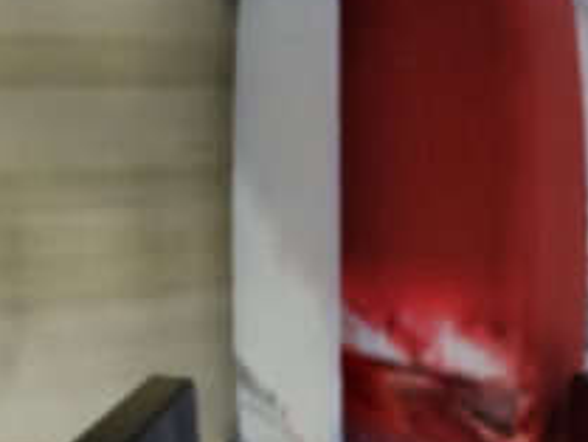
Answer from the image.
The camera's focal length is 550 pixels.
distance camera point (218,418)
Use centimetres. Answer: 13.7 cm
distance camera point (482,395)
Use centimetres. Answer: 7.9 cm
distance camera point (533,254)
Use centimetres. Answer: 7.6 cm
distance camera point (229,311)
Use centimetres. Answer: 13.9 cm
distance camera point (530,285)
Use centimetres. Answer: 7.6 cm
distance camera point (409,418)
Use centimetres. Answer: 9.1 cm
